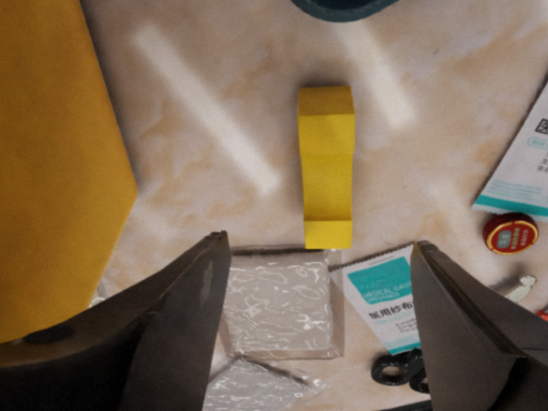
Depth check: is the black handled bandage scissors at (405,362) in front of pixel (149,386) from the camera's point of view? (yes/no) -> No
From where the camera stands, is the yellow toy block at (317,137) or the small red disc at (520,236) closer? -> The yellow toy block
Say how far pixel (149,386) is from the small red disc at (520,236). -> 209 mm
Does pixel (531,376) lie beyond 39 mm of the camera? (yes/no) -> Yes
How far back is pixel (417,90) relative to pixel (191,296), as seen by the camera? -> 77 mm
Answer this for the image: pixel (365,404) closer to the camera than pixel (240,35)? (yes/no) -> No
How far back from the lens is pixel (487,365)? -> 83 mm
